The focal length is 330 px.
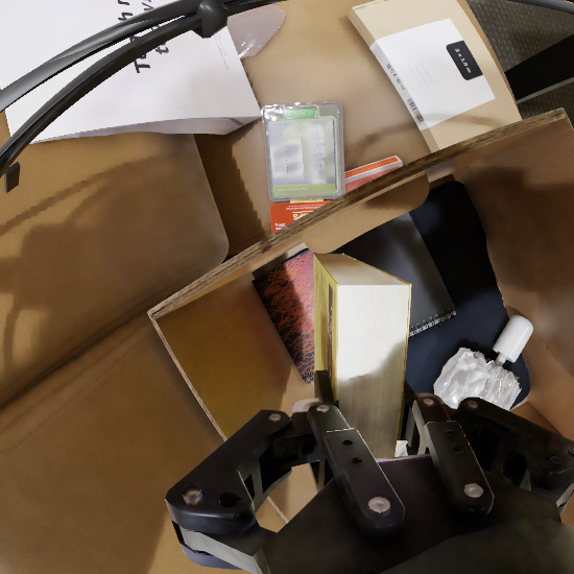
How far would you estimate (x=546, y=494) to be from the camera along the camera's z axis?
0.215 feet

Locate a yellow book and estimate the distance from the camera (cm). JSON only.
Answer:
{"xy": [374, 312], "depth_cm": 12.4}

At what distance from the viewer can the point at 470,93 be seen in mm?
336

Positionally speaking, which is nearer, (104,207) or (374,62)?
(104,207)

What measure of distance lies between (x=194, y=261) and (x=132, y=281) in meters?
0.083

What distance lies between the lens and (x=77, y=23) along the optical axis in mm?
168

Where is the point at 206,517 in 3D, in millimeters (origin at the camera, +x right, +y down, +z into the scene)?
(-20, 56, 66)

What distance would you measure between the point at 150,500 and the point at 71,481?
50mm

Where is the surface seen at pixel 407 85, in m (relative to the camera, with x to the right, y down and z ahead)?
(0.139, -0.243, 0.330)

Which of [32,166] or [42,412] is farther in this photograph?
[32,166]

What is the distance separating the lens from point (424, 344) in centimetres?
39.4

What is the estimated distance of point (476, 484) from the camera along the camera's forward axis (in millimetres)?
65

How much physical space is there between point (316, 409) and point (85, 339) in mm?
147

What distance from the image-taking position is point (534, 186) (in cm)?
22.5

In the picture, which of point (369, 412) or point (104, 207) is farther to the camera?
point (104, 207)

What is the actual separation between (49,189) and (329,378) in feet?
0.639

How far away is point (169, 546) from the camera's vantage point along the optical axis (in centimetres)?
14.5

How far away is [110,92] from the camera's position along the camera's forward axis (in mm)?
199
